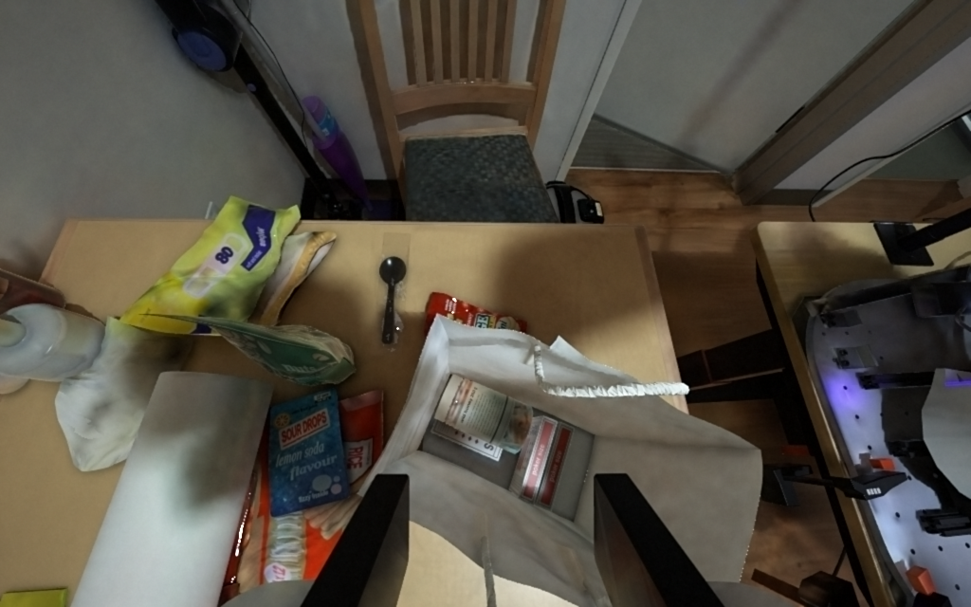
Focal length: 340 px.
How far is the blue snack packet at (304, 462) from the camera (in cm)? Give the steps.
Actual span ~ 12.3 cm
Edge pixels: (296, 399), (310, 507)
Span in the image = sqrt((310 - 296)**2 + (507 - 399)**2) = 109 px
Depth = focal length * actual span / span in the image = 340 * 12.3 / 109 = 38.4 cm
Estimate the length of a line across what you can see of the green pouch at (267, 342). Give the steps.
Actual span ~ 19.5 cm
Edge pixels: (186, 315), (355, 372)
Span in the image = sqrt((355 - 186)**2 + (372 - 315)**2) = 178 px
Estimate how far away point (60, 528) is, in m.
0.376
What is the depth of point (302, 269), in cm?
47.7
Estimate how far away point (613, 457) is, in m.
0.388
